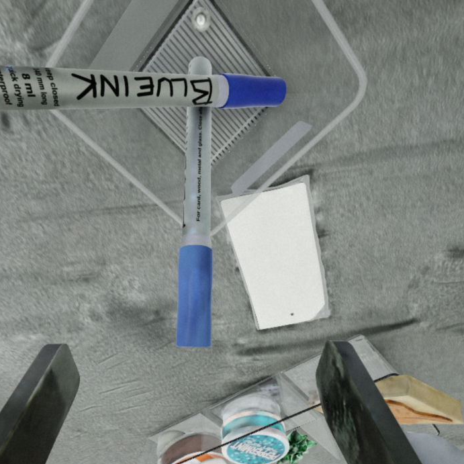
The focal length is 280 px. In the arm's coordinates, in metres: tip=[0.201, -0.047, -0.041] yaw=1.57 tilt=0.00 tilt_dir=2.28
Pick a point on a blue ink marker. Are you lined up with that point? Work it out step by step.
Blue ink marker: at (106, 86)
Where the gripper would land: (197, 307)
Gap right in the picture ~ -0.037 m
Gap up in the picture ~ 0.083 m
Picture right, in the arm's axes = (cos(yaw), sin(yaw)) = (cos(1.57), sin(1.57)) = (0.001, 1.000)
Picture up, in the arm's axes = (-sin(yaw), cos(yaw)) = (-1.000, 0.001)
Move = gap right * picture right + gap up * picture up = -0.037 * (0.001, 1.000) + 0.083 * (-1.000, 0.001) = (-0.083, -0.037) m
New position = tip + move = (0.201, -0.047) + (-0.083, -0.037) = (0.118, -0.084) m
Length of the move = sqrt((-0.083)**2 + (-0.037)**2) = 0.091 m
Lined up (within 0.02 m)? 0.091 >= 0.02, so no
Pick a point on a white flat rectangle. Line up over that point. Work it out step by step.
White flat rectangle: at (280, 258)
Where the gripper would land: (197, 307)
Gap right in the picture ~ 0.069 m
Gap up in the picture ~ -0.040 m, ignoring height (the point only appears above the landing spot because of the viewpoint)
Picture right, in the arm's axes = (cos(yaw), sin(yaw)) = (cos(1.57), sin(1.57)) = (0.001, 1.000)
Picture up, in the arm's axes = (-sin(yaw), cos(yaw)) = (-1.000, 0.001)
Move = gap right * picture right + gap up * picture up = 0.069 * (0.001, 1.000) + (-0.040) * (-1.000, 0.001) = (0.040, 0.069) m
New position = tip + move = (0.201, -0.047) + (0.040, 0.069) = (0.241, 0.022) m
Length of the move = sqrt(0.040**2 + 0.069**2) = 0.080 m
Lined up to begin with (within 0.02 m)? 0.080 >= 0.02, so no
